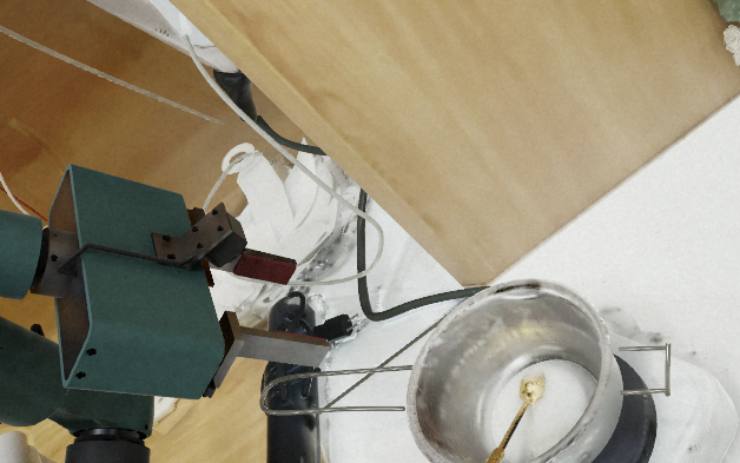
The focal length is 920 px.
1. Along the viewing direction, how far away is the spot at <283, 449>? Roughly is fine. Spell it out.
Twenty-seven inches.
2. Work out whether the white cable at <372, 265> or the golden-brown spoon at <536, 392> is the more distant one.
The white cable.
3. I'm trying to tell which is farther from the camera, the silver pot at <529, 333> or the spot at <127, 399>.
The spot at <127, 399>.
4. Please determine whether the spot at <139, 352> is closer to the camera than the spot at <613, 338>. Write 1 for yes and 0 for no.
1
